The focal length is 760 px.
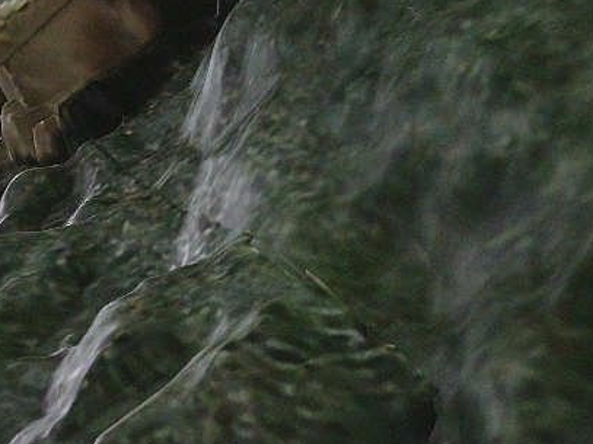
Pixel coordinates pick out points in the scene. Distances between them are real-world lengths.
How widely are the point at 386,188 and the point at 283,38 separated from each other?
0.164 meters

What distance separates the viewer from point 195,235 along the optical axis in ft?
1.658

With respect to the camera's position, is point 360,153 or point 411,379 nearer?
point 411,379

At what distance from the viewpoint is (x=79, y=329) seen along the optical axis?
1.638 feet

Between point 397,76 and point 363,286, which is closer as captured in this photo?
point 363,286

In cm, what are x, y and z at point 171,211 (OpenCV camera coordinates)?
(-9.1, -0.7, 55.1)

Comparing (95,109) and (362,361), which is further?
(95,109)

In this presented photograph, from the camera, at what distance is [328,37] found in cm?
49.7

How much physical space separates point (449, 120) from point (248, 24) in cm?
23.7

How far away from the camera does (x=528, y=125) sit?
356 mm

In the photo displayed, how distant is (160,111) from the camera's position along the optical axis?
2.192ft

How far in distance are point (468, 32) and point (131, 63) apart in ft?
1.324

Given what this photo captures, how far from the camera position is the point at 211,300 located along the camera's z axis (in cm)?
41.5

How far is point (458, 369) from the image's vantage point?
1.126 feet

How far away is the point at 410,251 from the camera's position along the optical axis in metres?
0.404

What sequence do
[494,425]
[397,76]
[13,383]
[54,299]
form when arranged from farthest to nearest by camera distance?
[54,299] > [13,383] > [397,76] > [494,425]

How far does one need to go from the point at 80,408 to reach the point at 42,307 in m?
0.132

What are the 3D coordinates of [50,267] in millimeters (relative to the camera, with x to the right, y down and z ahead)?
(-175, 32, 535)

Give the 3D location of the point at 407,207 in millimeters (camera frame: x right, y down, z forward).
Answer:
(59, -8, 410)

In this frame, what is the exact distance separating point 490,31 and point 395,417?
0.643 ft

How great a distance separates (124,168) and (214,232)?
0.179 metres

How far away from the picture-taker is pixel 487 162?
1.210 feet

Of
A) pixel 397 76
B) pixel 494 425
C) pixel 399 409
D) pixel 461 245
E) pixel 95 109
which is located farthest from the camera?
pixel 95 109
